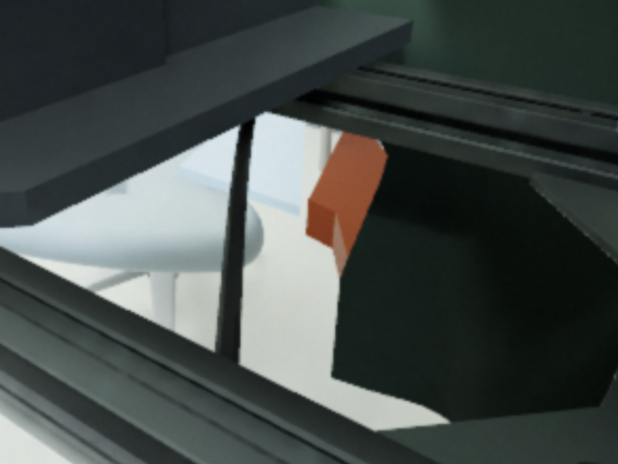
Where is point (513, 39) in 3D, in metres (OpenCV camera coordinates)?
(0.069, -0.065, 0.255)

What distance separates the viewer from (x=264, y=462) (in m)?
0.09

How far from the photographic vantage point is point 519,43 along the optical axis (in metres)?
0.25

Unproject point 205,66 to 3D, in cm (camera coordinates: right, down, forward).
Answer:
(-3.2, -4.9, 21.0)

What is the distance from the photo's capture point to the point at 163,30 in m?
0.20

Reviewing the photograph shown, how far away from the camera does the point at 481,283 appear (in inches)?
11.62

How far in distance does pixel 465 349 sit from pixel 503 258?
0.05 m

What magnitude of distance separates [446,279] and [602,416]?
18.5 cm

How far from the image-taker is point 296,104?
250 millimetres

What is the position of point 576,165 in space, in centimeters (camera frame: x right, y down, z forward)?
(7.5, -1.8, 20.9)

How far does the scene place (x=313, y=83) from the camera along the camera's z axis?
21.8 centimetres

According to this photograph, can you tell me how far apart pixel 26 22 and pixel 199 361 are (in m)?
0.11

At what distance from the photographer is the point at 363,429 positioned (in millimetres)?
93

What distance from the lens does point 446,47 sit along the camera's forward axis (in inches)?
10.81

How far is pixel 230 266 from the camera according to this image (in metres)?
0.14

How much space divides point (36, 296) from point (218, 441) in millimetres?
48

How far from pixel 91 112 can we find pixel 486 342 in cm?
20.3

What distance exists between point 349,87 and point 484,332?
130mm
